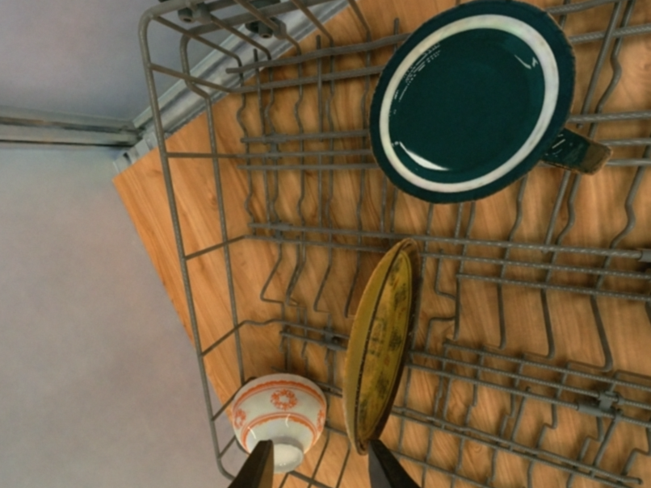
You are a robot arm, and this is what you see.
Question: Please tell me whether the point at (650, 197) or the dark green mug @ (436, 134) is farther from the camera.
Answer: The point at (650, 197) is farther.

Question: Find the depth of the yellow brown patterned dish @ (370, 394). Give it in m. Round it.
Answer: It's roughly 0.21 meters from the lens.

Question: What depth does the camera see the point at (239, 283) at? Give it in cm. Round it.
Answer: 34 centimeters or so.

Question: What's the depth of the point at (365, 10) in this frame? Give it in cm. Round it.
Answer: That's 23 centimeters.

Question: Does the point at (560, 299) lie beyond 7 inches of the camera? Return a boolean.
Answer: true

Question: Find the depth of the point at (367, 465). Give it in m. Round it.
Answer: It's about 0.35 meters away.

